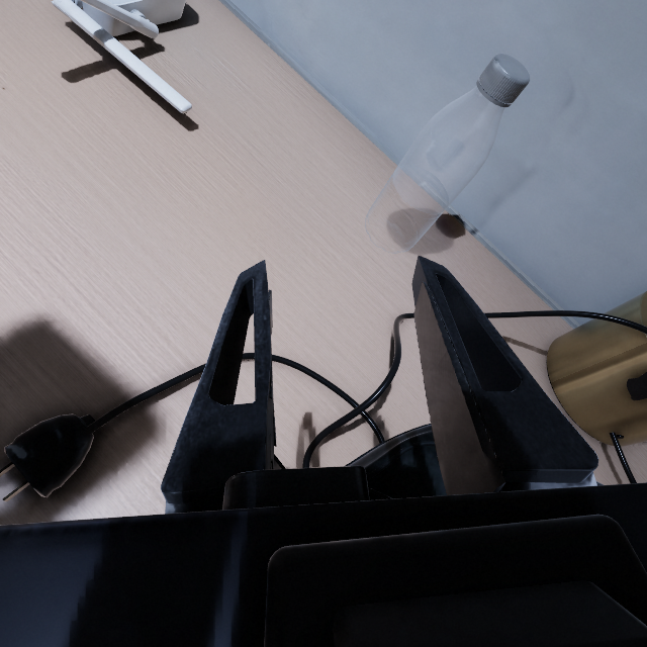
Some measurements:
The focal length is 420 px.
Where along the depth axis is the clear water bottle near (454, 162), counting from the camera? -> about 31.7 centimeters
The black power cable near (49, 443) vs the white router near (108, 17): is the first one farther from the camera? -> no
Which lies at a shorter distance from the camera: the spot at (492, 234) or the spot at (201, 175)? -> the spot at (201, 175)
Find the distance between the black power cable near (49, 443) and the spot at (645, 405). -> about 43.5 centimeters
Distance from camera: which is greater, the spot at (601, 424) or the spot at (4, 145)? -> the spot at (601, 424)
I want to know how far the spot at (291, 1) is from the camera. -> about 46.8 centimeters
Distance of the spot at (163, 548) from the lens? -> about 4.7 centimeters
